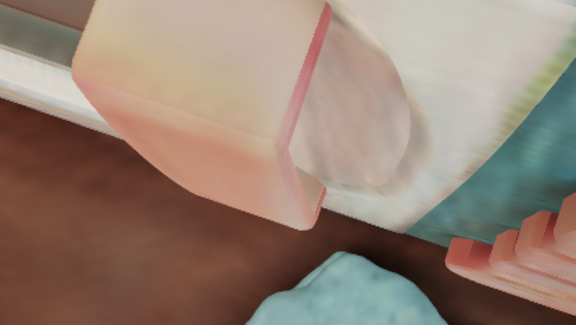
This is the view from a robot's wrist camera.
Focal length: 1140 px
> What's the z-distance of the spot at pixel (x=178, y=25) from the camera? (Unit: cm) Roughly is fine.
I'd estimate 9 cm.
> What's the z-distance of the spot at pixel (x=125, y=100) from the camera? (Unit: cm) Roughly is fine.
I'd estimate 9 cm.
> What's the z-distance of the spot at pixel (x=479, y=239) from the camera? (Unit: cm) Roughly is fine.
I'd estimate 18 cm.
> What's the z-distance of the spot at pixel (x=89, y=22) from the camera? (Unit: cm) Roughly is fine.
I'd estimate 9 cm.
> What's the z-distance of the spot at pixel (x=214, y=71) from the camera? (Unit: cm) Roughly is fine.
I'd estimate 9 cm.
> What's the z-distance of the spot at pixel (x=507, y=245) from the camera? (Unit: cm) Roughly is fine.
I'd estimate 16 cm.
